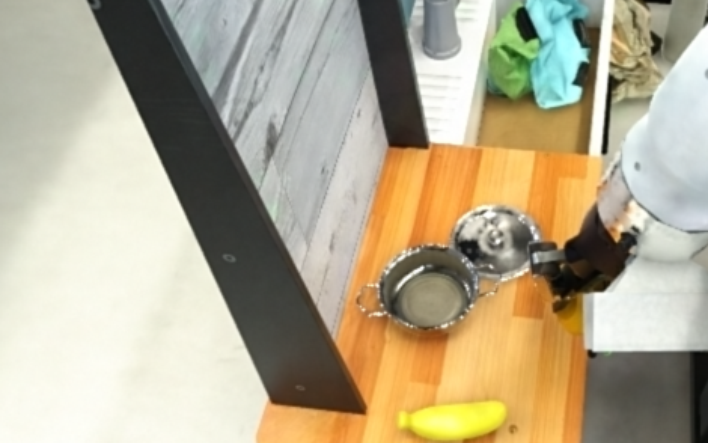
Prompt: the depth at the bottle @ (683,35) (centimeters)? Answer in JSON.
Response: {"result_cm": 165.0}

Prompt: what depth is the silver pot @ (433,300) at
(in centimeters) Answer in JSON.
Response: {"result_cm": 76.1}

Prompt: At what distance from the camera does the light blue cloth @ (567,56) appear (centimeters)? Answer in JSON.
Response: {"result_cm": 104.7}

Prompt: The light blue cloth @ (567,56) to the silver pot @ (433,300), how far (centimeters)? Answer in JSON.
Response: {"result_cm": 46.9}

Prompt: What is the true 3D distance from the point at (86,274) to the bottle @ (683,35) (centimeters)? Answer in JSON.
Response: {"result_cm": 135.2}

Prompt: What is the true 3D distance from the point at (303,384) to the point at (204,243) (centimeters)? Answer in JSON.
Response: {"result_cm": 20.3}

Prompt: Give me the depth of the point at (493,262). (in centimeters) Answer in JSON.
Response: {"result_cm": 77.5}

